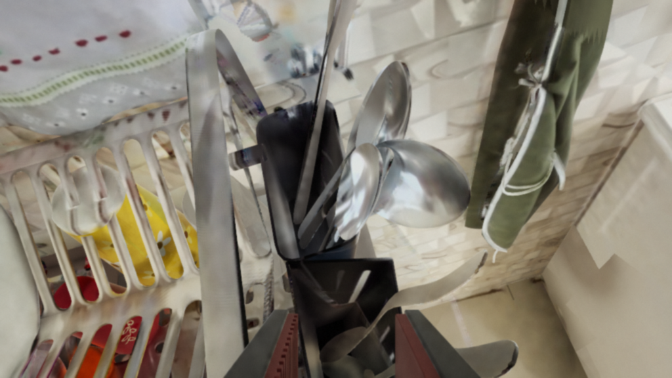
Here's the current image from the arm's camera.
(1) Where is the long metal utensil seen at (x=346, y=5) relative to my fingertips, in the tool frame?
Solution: In the end effector's own frame, reaching the long metal utensil seen at (x=346, y=5) takes a move of 0.4 cm to the right, 16.4 cm up and 16.1 cm forward.
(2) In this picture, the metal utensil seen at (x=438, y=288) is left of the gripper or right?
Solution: My answer: right.
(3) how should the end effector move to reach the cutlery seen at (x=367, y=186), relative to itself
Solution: The fingertips need to go 1.3 cm to the right, 4.9 cm up and 9.3 cm forward.
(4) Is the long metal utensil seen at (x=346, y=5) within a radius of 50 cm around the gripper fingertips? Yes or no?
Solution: Yes.
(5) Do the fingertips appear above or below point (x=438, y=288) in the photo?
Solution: In the photo, the fingertips are below point (x=438, y=288).
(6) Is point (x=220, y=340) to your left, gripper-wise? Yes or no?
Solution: Yes.
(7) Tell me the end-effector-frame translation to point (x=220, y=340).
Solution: The hand-frame displacement from the fingertips to point (x=220, y=340) is 5.6 cm to the left, 2.1 cm down and 7.2 cm forward.
